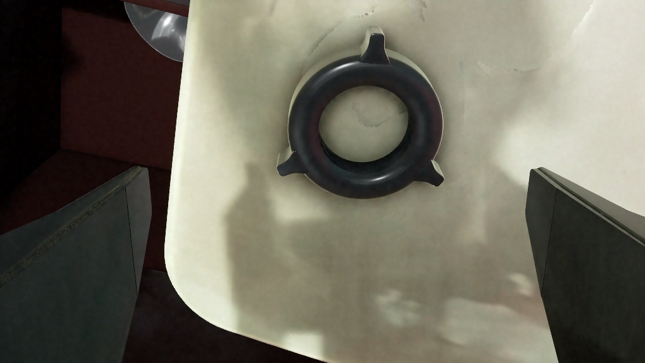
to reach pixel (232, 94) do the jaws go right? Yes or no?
No
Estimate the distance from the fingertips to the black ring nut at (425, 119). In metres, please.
0.071 m
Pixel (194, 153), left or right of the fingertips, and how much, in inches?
Left 2.1 in
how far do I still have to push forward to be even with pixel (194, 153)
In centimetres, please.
7.9 cm
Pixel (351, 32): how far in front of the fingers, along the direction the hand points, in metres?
0.073 m
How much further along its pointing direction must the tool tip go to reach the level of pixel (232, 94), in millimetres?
76 mm
